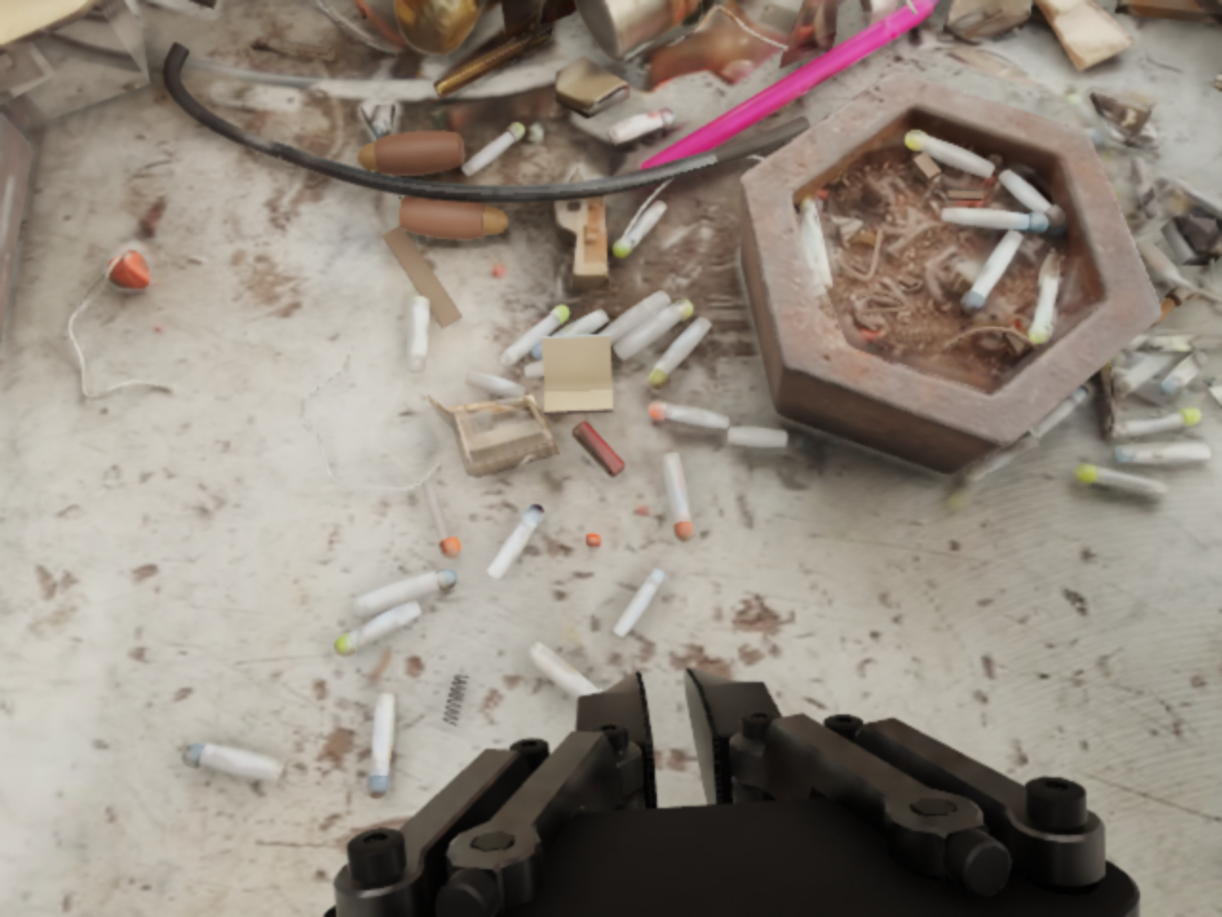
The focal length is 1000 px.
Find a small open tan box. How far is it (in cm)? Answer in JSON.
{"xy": [520, 426], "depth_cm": 31.0}
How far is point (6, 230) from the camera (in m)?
0.329
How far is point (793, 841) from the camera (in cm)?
12.6
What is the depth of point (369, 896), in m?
0.108
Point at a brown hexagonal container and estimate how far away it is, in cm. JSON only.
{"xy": [863, 337], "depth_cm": 28.4}
